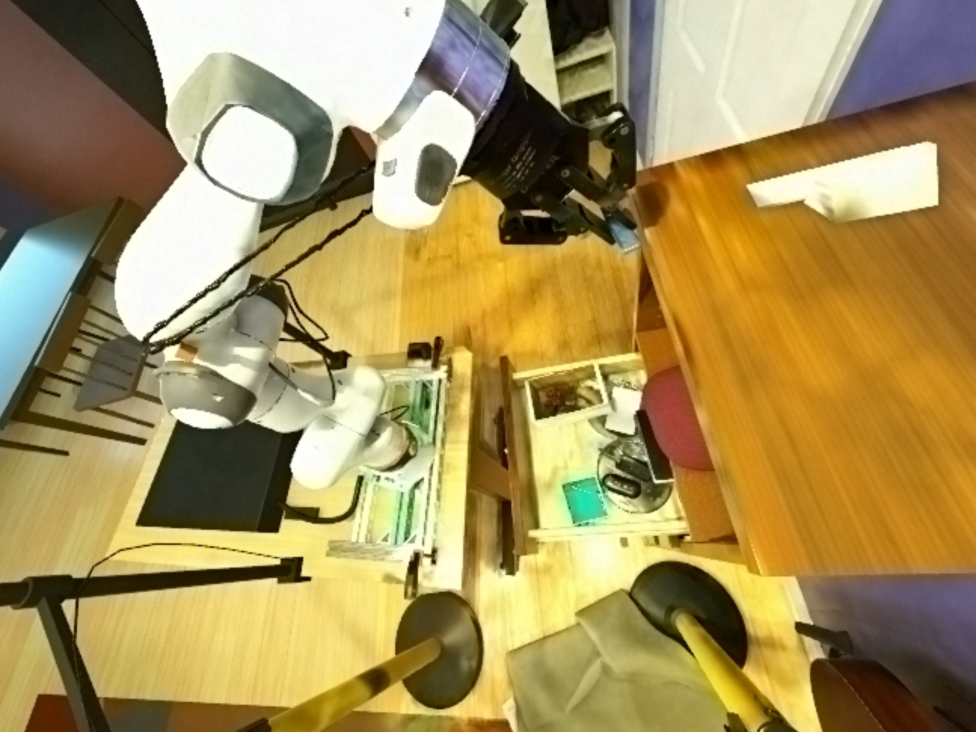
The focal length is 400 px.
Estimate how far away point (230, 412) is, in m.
0.498
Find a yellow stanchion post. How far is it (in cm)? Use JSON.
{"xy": [435, 625], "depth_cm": 153.9}
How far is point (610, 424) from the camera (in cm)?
78.9
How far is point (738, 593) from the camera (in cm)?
135.0
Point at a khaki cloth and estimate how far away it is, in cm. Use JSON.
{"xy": [581, 672], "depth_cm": 135.2}
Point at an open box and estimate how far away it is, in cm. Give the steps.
Pixel: (596, 402)
Edge pixels: (529, 406), (606, 387)
Size in pixels = √((606 − 529)² + (406 − 387)²) = 79 px
True size ≈ 14.6 cm
Distance from the camera = focal length × true size / size in pixels = 400 × 14.6 / 79 = 73.9 cm
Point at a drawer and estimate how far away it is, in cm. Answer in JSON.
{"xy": [542, 519], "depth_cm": 75.7}
